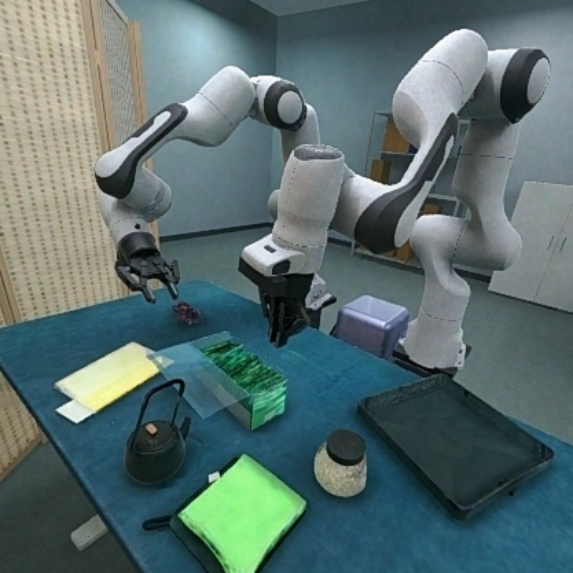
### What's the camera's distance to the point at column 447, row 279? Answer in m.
0.82 m

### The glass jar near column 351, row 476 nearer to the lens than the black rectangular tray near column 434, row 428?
yes

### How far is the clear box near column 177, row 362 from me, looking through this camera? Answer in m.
0.70 m

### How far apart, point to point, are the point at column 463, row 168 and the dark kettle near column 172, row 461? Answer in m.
0.82 m

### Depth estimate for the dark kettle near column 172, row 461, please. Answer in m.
0.54 m

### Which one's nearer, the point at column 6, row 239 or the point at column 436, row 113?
the point at column 436, row 113

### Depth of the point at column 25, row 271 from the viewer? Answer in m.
1.30 m

